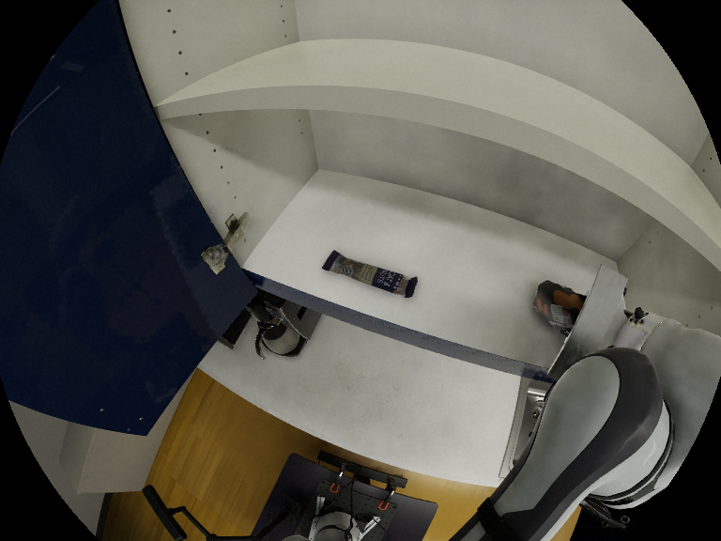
What's the as-the-crow-flies distance from the snack bar at pixel (335, 259) to the coffee carafe at pixel (287, 339)? Use m. Round it. Use a full sentence. A string stretched from the snack bar at pixel (335, 259) to the coffee carafe at pixel (287, 339) would measure 0.61 m.
Please verify whether the lens is less than 0.8 m from the snack bar at pixel (335, 259). Yes or no? yes
At what distance from the camera does point (459, 508) appear? Use m. Round it. Use a full sentence. The z-distance from the camera to point (459, 508) is 1.15 m.
What is the distance between the camera and the coffee carafe at pixel (287, 339)? Use m. Round it. Use a full sentence. The coffee carafe at pixel (287, 339) lies at roughly 0.94 m from the camera.
Give me the depth of point (591, 315). Use m. Round it. Use a full sentence. The range from the camera to point (591, 315) is 0.19 m.
